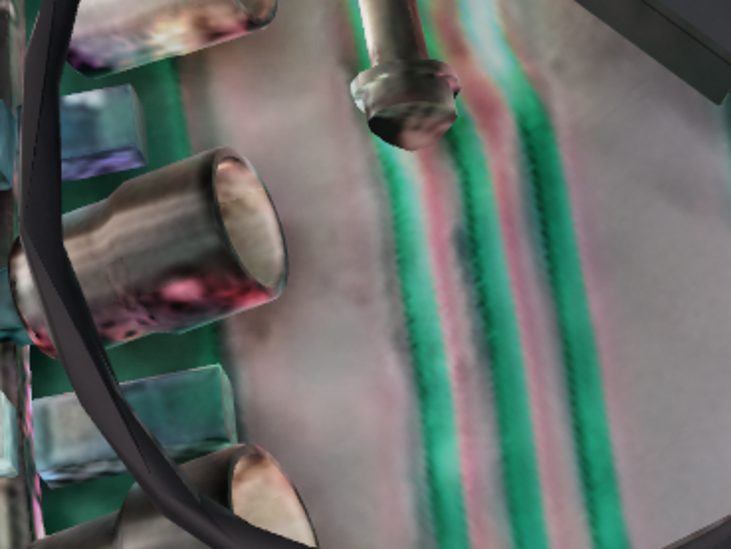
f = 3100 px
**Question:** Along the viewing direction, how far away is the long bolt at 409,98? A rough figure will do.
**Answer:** 21 inches

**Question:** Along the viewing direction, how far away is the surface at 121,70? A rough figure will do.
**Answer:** 22 inches

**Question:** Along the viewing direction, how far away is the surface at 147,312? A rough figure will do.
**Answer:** 20 inches

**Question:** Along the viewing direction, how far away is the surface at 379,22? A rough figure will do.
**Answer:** 21 inches

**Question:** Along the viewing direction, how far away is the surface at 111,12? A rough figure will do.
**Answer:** 21 inches

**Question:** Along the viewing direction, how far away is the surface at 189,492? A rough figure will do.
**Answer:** 14 inches

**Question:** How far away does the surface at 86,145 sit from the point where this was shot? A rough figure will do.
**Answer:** 21 inches

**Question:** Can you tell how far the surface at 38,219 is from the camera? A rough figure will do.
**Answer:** 16 inches

